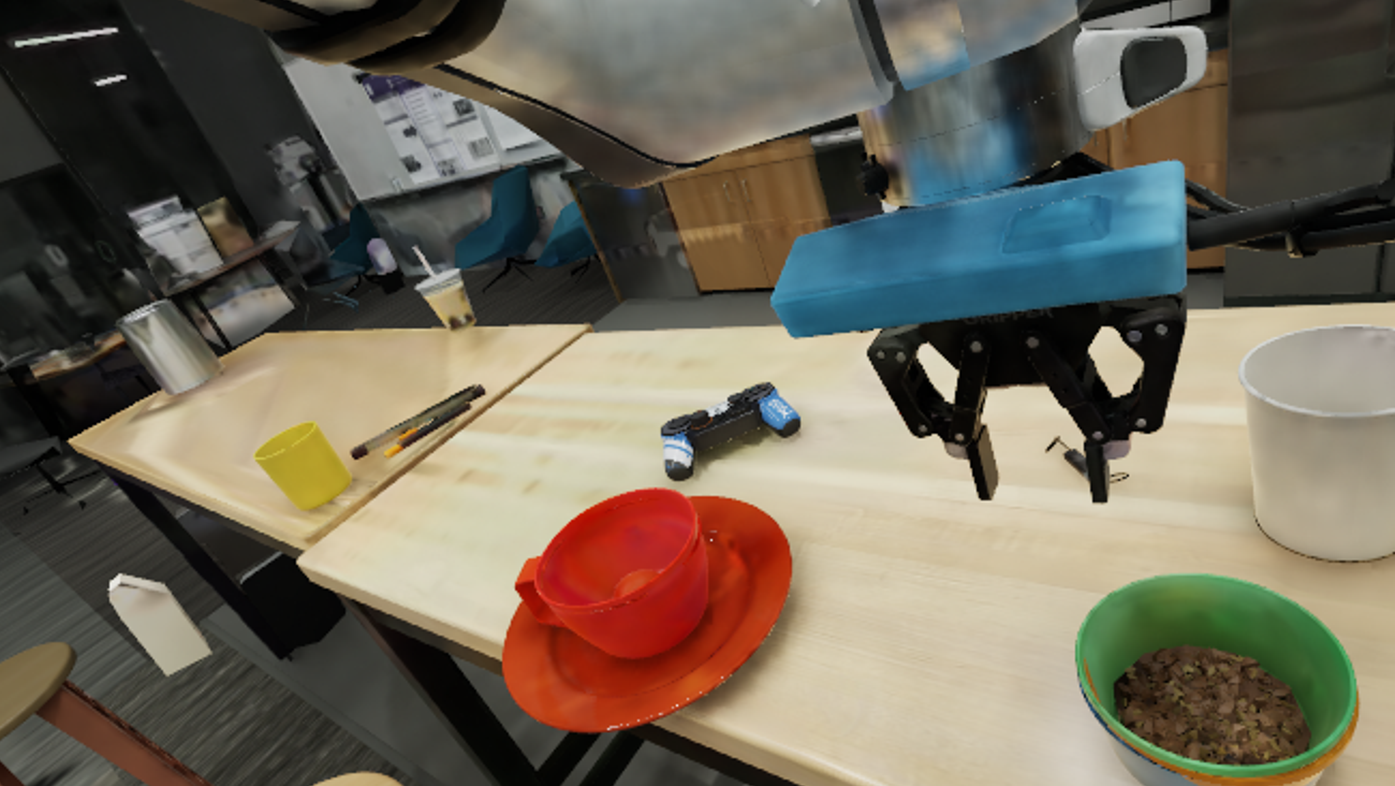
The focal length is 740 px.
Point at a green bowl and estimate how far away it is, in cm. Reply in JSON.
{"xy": [1129, 608], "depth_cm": 42.7}
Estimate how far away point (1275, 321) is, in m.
0.688
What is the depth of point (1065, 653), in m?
0.474
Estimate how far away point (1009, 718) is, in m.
0.451
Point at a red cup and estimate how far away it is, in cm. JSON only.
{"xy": [647, 518], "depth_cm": 65.6}
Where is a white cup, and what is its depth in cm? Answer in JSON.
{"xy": [1346, 417], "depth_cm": 40.5}
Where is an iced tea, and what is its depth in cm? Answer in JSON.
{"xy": [453, 290], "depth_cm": 155.7}
